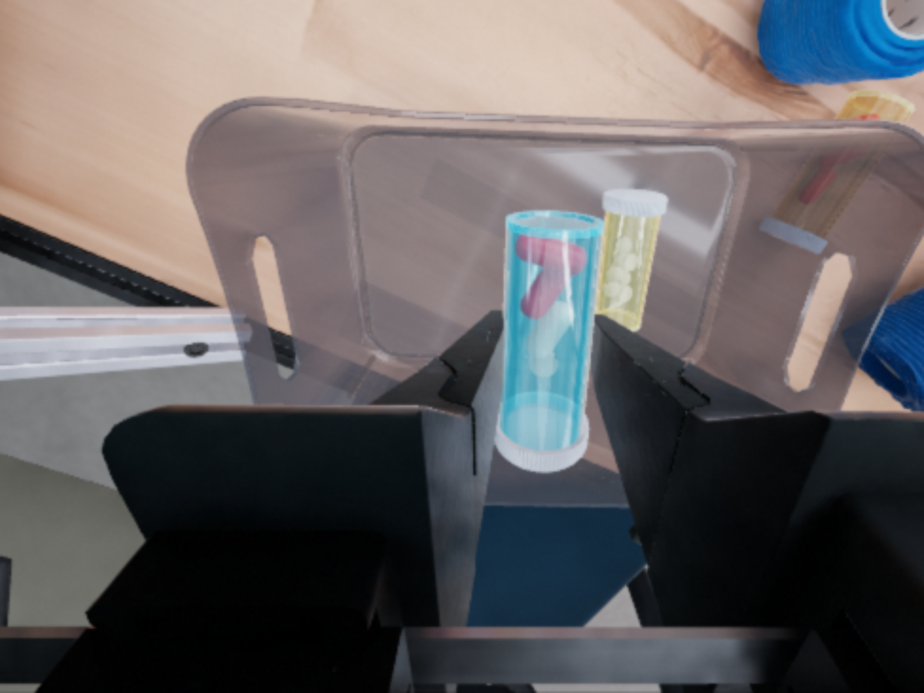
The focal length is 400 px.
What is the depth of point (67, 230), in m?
0.192
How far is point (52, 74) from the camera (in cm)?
16.6
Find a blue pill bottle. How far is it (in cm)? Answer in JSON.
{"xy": [567, 277], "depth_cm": 8.5}
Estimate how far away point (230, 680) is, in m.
0.033
